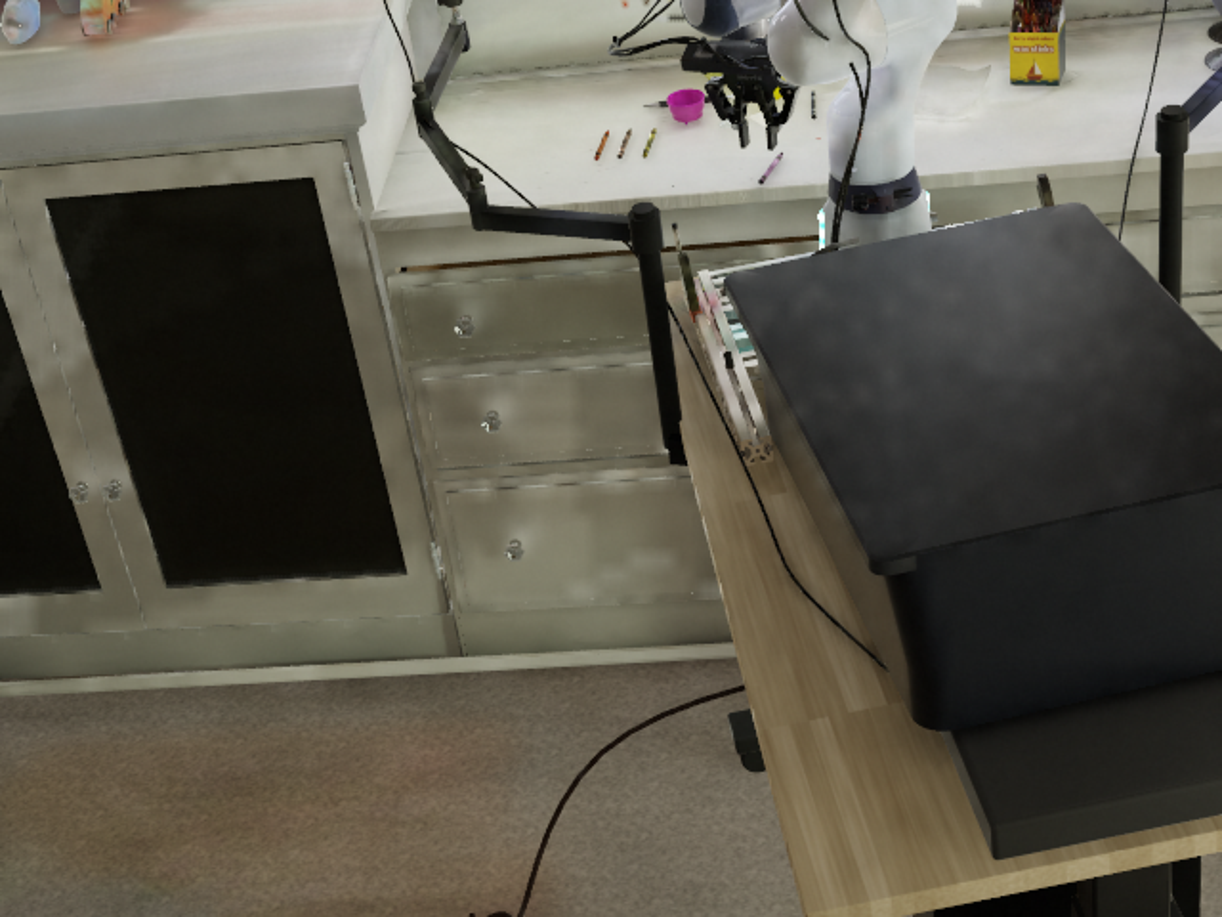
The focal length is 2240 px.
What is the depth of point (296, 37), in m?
3.314
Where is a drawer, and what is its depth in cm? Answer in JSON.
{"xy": [602, 423], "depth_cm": 346.4}
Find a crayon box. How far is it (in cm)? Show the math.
Location: (1047, 58)
Opposite edges: (1010, 42), (1064, 42)
Span in the image = 1064 - 1010 = 54 px
True span ≈ 8.0 cm
Distance from the camera = focal length · true span / span in the image = 2240 · 8.0 / 54 = 331.9 cm
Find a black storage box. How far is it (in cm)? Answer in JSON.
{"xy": [955, 499], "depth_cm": 217.0}
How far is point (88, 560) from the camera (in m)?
3.741
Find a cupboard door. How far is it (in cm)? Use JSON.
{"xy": [296, 455], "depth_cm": 357.8}
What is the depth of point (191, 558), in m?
3.720
